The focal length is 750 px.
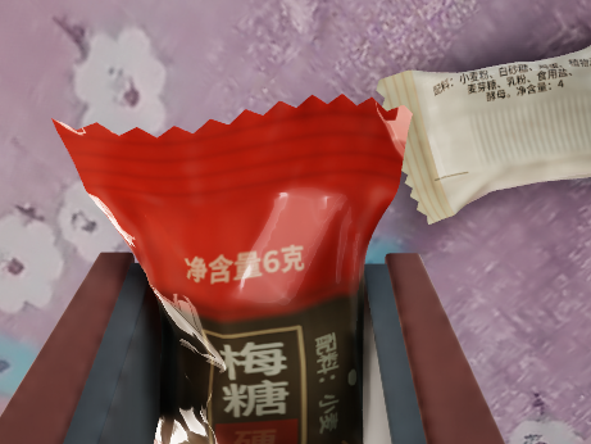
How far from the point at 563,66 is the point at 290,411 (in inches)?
3.67

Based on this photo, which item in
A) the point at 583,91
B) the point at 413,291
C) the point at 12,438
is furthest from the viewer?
the point at 583,91

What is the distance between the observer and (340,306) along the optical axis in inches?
3.35

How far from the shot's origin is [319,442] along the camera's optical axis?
0.292 feet

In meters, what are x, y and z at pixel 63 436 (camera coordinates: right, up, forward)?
(-0.020, -0.019, 0.066)

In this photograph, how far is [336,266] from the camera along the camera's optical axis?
84 mm

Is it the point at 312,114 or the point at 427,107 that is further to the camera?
the point at 427,107

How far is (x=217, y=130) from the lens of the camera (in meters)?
0.080

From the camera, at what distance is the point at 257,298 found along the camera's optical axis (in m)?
0.080

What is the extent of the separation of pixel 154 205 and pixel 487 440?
42 mm

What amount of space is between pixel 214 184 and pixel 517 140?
0.287 ft

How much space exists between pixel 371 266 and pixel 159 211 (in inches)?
1.06

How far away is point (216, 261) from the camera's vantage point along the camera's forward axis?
3.19 inches

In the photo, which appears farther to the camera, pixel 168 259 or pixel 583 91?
pixel 583 91

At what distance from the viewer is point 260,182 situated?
83mm

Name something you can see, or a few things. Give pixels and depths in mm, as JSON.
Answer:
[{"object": "red brown candy packet", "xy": [305, 182], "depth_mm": 84}, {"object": "small white packet", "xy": [519, 132], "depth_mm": 150}]

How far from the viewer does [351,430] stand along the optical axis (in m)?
0.091

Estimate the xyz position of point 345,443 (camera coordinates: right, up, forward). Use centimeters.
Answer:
(0.6, -2.7, 9.1)
